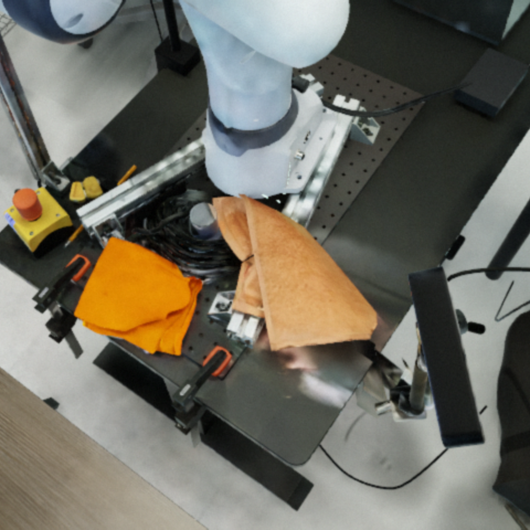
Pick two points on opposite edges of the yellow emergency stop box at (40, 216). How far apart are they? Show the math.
Actual span ≈ 7.9 cm
Opposite edges: (17, 235), (57, 203)
Span in the image = √((57 − 17)² + (235 − 203)²) = 51 px
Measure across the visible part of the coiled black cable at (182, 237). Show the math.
Actual span ≈ 13.1 cm
Opposite edges: (168, 197), (197, 278)
Span in the image = √((197 − 168)² + (278 − 197)²) = 86 px
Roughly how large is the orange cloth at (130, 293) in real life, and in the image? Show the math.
Actual span ≈ 16.5 cm
Opposite edges: (89, 278), (191, 316)
Span in the image = √((191 − 89)² + (316 − 278)²) = 109 px
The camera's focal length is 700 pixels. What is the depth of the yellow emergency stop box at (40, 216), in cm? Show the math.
Distance = focal length × actual span ÷ span in the image = 700 × 7.9 ÷ 51 = 108.4 cm
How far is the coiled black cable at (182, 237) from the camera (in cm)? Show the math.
Distance = focal length × actual span ÷ span in the image = 700 × 13.1 ÷ 86 = 106.6 cm
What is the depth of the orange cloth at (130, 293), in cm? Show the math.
Distance = focal length × actual span ÷ span in the image = 700 × 16.5 ÷ 109 = 106.0 cm
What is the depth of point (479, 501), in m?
1.518
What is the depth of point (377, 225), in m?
1.082
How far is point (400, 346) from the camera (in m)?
1.705
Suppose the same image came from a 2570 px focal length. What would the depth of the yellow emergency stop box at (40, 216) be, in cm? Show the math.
Distance = focal length × actual span ÷ span in the image = 2570 × 7.9 ÷ 51 = 398.1 cm
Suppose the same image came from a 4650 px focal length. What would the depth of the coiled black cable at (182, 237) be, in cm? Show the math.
Distance = focal length × actual span ÷ span in the image = 4650 × 13.1 ÷ 86 = 708.3 cm
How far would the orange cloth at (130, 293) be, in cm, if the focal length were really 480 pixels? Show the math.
Distance = focal length × actual span ÷ span in the image = 480 × 16.5 ÷ 109 = 72.7 cm
